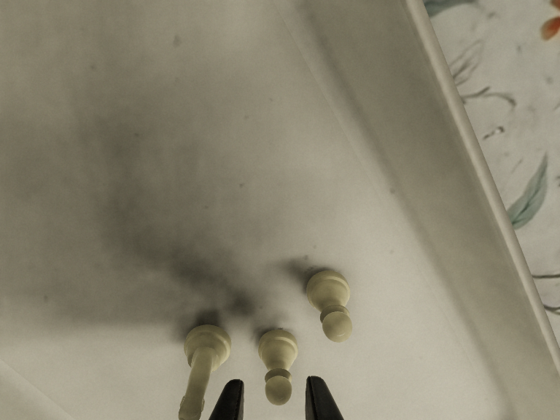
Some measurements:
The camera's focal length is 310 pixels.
As the crow flies, the point at 329,317 to the white chess pawn @ 280,353 is 3 centimeters.
Measured from the camera, the white chess pawn @ 280,353 is 11 centimeters away.
Measured from the camera, the farther of the point at 90,384 and the point at 72,114 is the point at 90,384.
The white chess knight @ 204,355 is at a depth of 10 centimeters.
The z-distance from the camera to the point at 216,278 is 11 centimeters.
